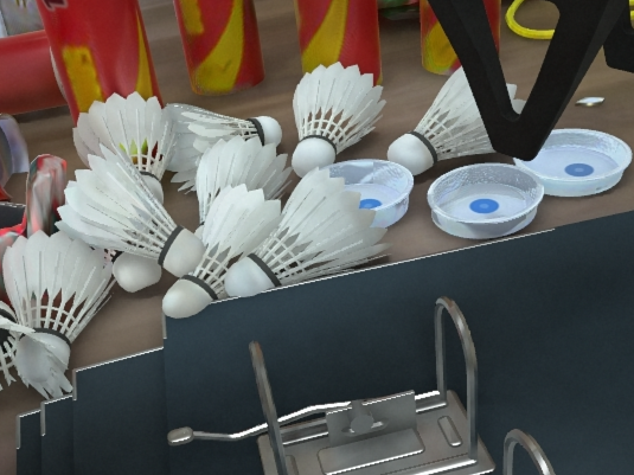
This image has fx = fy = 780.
[request] Looking at this photo, what's the depth of the dark flat folder at (29,445) (centimetres)?
[reply] 32.6 cm
[request] For this image, is the white shuttlecock at (239,220) less than 17 cm away from the camera?
[reply] No
[request] What is the depth value of the silver metal ring mechanism at (408,428) (centimetres)?
[reply] 29.5 cm
[request] How far is the surface at (317,347) from me, looking through this camera (centimetres)?
[reply] 34.5 cm
